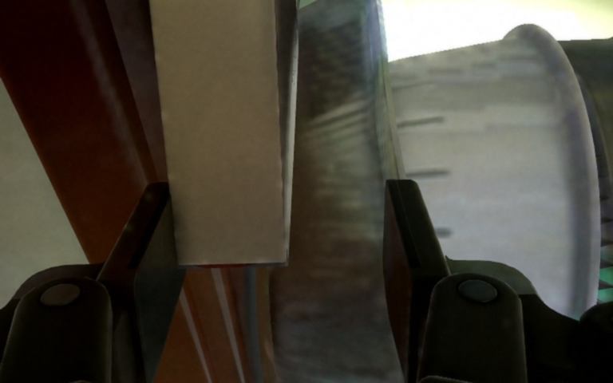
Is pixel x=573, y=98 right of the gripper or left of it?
right
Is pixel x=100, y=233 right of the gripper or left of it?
left
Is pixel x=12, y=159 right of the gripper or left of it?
left
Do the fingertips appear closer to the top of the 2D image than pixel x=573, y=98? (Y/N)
N
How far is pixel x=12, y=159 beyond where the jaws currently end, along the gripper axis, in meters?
0.138
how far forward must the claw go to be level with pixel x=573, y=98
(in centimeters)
15.4
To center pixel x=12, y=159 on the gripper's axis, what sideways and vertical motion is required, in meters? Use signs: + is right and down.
[-0.129, 0.043]
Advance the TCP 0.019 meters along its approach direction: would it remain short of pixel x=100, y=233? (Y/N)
Y
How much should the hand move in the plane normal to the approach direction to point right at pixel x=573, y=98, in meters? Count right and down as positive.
[0.128, 0.019]
